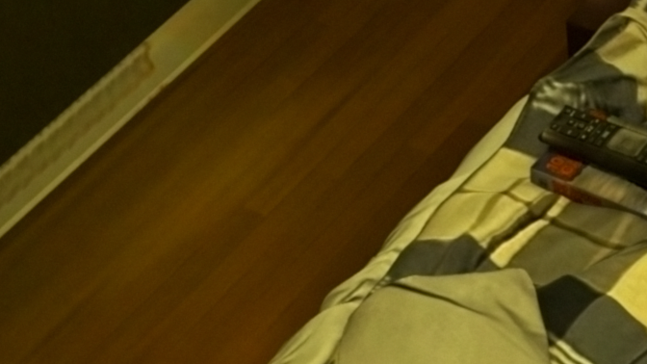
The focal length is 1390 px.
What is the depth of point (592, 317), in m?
1.258
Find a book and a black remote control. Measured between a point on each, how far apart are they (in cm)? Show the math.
Book: pixel (632, 195), depth: about 137.0 cm
Black remote control: pixel (639, 150), depth: about 136.7 cm
Gap in the image plane: about 4.4 cm
Depth gap = 137.0 - 136.7 = 0.3 cm
Distance = sqrt(gap in the image plane^2 + depth gap^2) = sqrt(4.4^2 + 0.3^2) = 4.4 cm
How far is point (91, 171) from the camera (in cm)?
258.7
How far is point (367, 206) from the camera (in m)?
2.415
